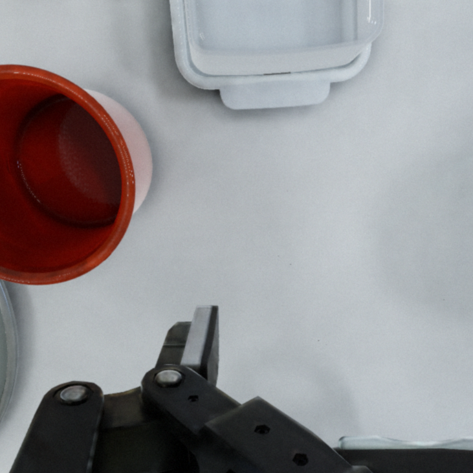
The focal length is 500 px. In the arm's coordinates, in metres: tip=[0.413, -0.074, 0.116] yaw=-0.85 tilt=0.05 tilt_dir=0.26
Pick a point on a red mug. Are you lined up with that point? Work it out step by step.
Red mug: pixel (23, 167)
Where the gripper would land: (299, 223)
Error right in the image ~ -0.159 m
Error up in the image ~ 0.032 m
Image right, in the arm's axes = (cos(yaw), sin(yaw)) = (cos(-0.85), sin(-0.85)) = (0.660, -0.751)
Image up, in the arm's axes = (-sin(yaw), cos(yaw)) = (0.751, 0.660)
Move = error right * image right + error up * image up = -0.159 * (0.660, -0.751) + 0.032 * (0.751, 0.660) = (-0.081, 0.141) m
Goal = tip + move = (0.413, -0.074) + (-0.081, 0.141) = (0.332, 0.067) m
Length of the move = sqrt((-0.081)**2 + 0.141**2) = 0.163 m
Lined up (within 0.02 m)? 0.163 >= 0.02, so no
